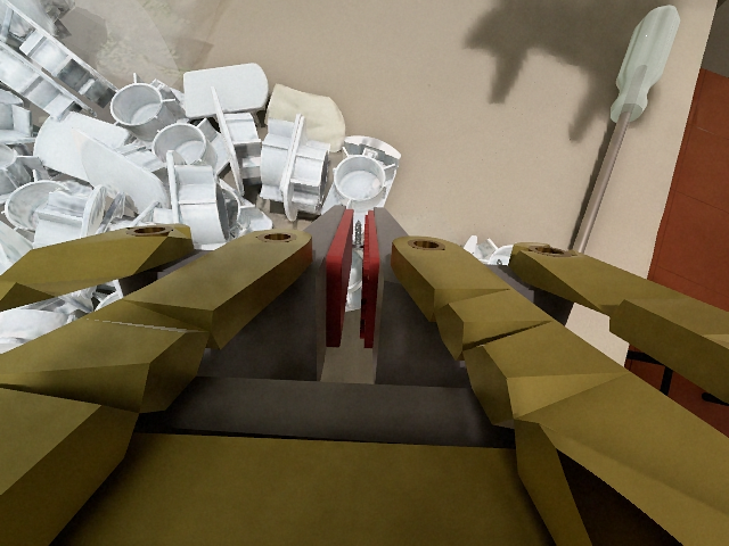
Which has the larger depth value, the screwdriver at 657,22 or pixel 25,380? screwdriver at 657,22
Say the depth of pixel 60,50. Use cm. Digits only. 12.5
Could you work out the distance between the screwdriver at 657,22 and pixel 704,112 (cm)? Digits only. 169.9
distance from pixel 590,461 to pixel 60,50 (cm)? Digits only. 21.4
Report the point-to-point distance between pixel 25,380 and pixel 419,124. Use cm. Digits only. 17.6
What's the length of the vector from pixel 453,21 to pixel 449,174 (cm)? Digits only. 11.0
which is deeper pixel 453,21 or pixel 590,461 pixel 453,21
